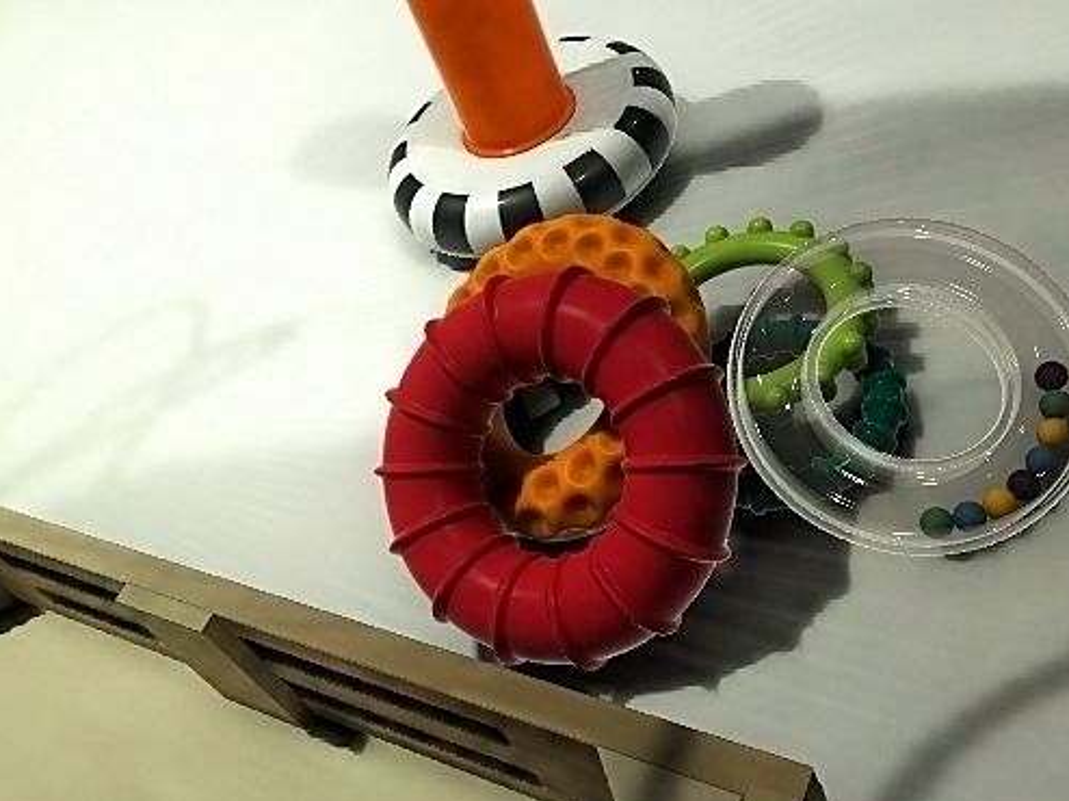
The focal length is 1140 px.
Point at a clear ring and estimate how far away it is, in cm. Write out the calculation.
Location: (964, 278)
Edges: (914, 219), (914, 556)
Span in the image = 556 − 219 = 337 px
True span ≈ 8.1 cm
Depth = focal length × true span / span in the image = 1140 × 8.1 / 337 = 27.4 cm
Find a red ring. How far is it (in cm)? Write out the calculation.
Location: (429, 427)
Edges: (534, 662), (588, 270)
Span in the image = √((588 − 534)² + (662 − 270)²) = 396 px
True span ≈ 9.1 cm
Depth = focal length × true span / span in the image = 1140 × 9.1 / 396 = 26.2 cm
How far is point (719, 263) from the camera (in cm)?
31.8
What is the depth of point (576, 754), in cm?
21.3
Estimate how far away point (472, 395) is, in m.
0.276
